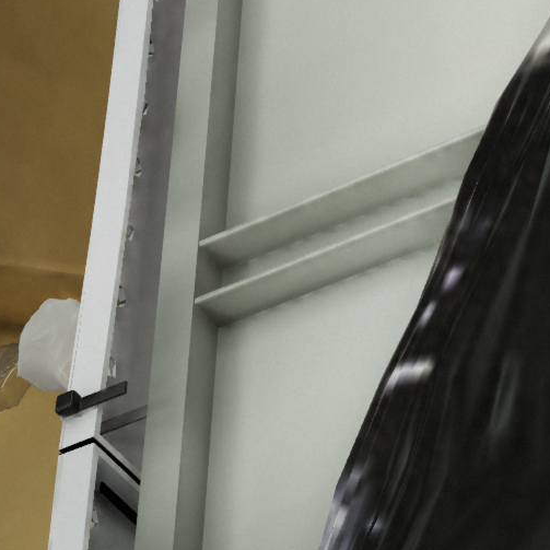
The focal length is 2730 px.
What's the distance from my viewpoint to point (268, 297)? 727 mm
I'm wondering how far point (71, 408) is from point (412, 523). 128 mm
What's the camera depth reading for point (71, 408)? 709 mm
Which sits in front relative to the camera, point (355, 148) or point (412, 523)? point (412, 523)
How far do you reckon point (355, 148) is from point (167, 28)? 112 mm
Can you see whether point (71, 510) or point (167, 28) is farther from the camera? point (167, 28)
Compute the depth of point (281, 203) in camera coordinates. 755 mm
